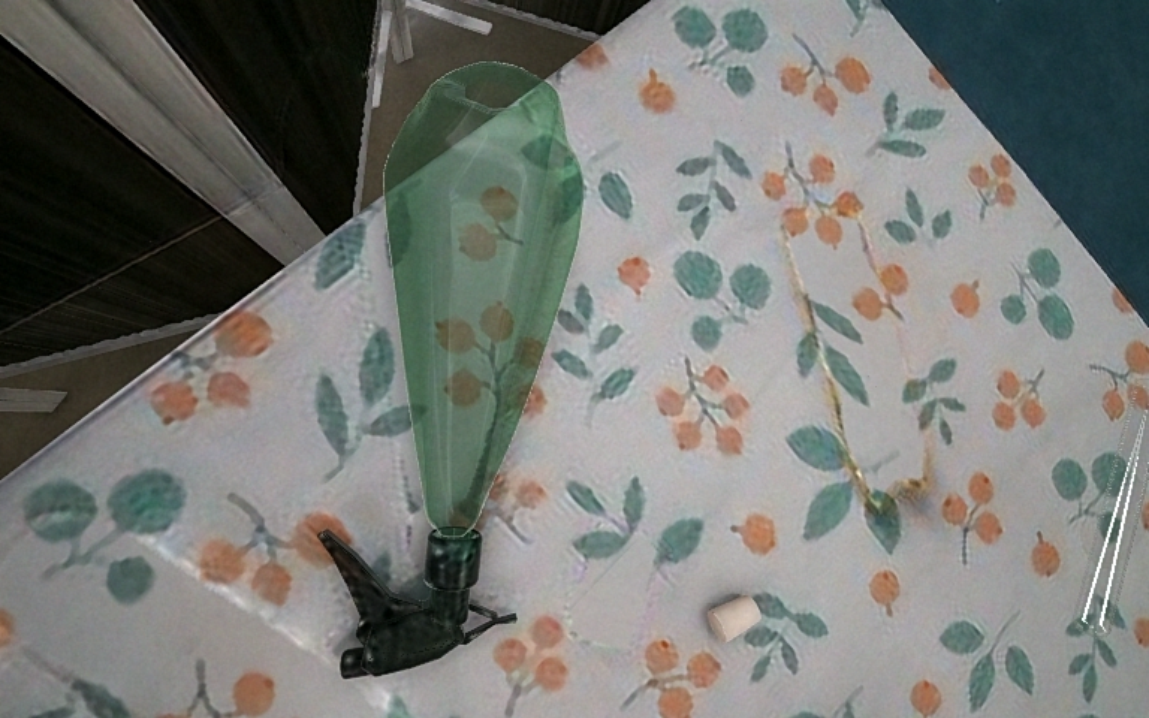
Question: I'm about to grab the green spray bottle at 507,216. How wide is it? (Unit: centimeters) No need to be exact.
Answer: 9 cm.

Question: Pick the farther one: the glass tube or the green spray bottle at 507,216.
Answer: The glass tube.

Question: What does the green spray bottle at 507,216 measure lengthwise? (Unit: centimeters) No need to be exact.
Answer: 19 cm.

